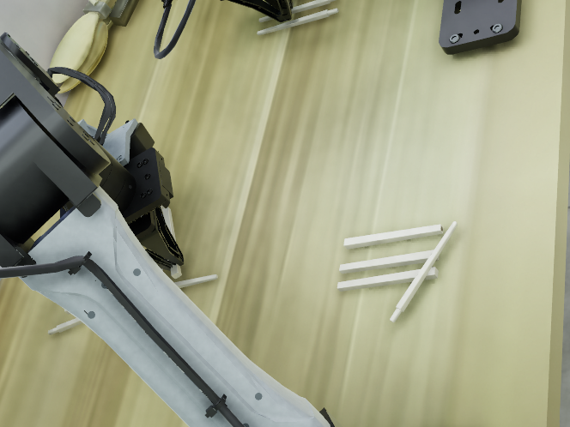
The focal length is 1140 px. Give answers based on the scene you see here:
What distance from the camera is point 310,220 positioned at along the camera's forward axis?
3.215 ft

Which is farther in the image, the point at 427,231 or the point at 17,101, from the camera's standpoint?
the point at 427,231

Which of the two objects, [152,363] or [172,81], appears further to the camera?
[172,81]

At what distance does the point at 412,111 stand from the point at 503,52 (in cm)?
9.2

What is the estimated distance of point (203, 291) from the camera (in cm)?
99.9

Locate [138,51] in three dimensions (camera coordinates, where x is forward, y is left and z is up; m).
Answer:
(1.256, 0.162, 0.179)

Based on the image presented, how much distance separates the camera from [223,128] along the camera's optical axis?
1.108 m

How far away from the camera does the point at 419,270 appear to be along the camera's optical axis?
0.881m

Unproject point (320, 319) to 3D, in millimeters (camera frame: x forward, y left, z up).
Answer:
(914, -29, -85)

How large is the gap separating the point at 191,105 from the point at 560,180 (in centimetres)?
42.1

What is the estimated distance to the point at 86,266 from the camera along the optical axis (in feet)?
1.974

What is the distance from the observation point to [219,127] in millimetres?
1112

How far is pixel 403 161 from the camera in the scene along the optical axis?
963 mm

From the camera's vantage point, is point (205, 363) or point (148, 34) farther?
point (148, 34)

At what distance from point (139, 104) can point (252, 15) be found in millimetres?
152

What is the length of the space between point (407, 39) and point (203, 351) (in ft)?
1.661

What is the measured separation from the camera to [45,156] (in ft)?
1.955
